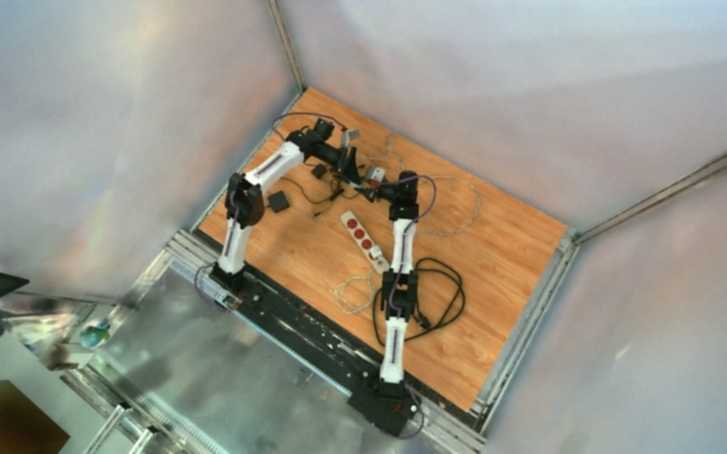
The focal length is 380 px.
* **lens-to-point x=374, y=330 distance:** 1.25 m
* **less depth (point x=320, y=413 vs point x=284, y=234):** point x=320, y=413
* **point x=94, y=345 depth estimate:** 1.23 m
* **the power strip cable near x=429, y=330 depth value:** 1.23 m
